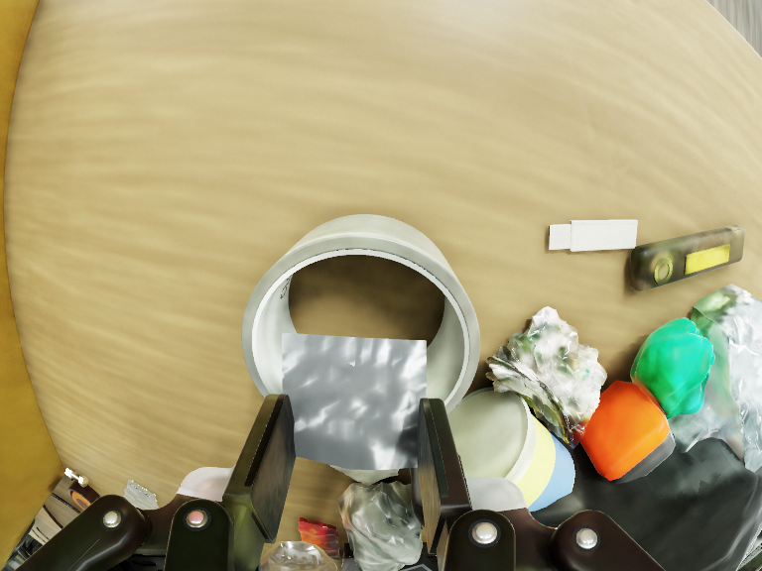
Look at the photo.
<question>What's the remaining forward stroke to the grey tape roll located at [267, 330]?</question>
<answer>About 1.7 inches</answer>
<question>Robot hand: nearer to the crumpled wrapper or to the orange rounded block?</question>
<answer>The crumpled wrapper</answer>
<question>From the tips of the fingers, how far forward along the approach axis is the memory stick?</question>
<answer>About 2.9 inches</answer>
